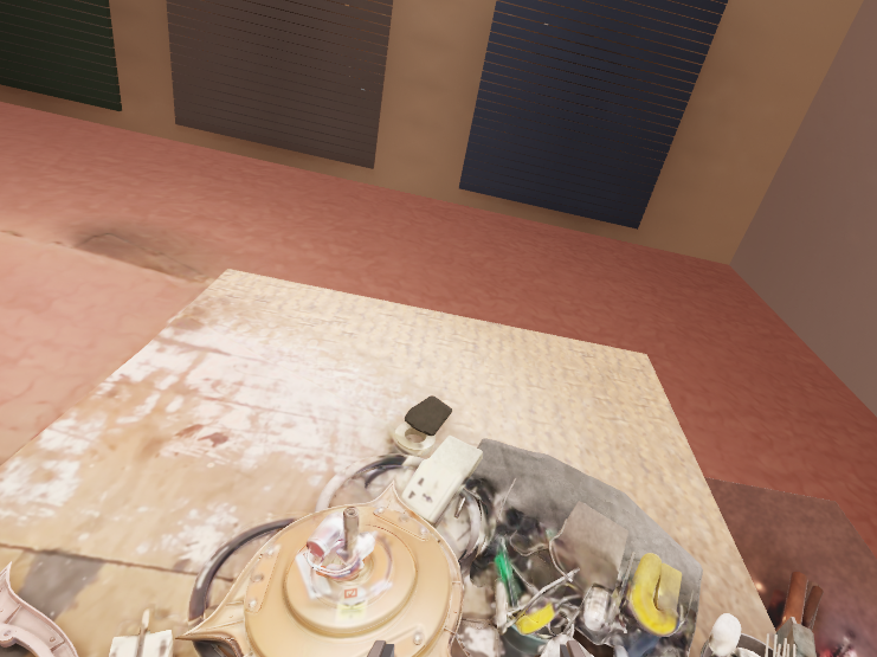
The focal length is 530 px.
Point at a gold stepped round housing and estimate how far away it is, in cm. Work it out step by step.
Position in the image: (355, 567)
Edge pixels: (202, 622), (463, 586)
Size in the image = sqrt((463 - 202)^2 + (622 - 586)^2) = 263 px
True size ≈ 26.6 cm
Distance = focal length * true size / size in the image = 530 * 26.6 / 263 = 53.6 cm
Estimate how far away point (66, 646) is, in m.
0.487
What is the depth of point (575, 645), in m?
0.182
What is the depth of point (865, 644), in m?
1.056
